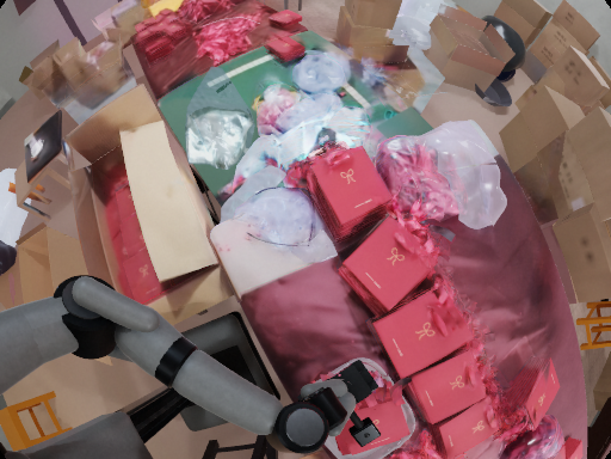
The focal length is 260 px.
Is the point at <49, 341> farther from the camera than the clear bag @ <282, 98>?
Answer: no
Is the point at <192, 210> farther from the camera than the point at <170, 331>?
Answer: yes
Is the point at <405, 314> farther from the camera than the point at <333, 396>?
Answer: yes
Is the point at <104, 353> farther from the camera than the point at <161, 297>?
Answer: no
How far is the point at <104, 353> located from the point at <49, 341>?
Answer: About 76mm.
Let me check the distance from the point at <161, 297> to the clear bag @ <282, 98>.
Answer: Around 816mm.
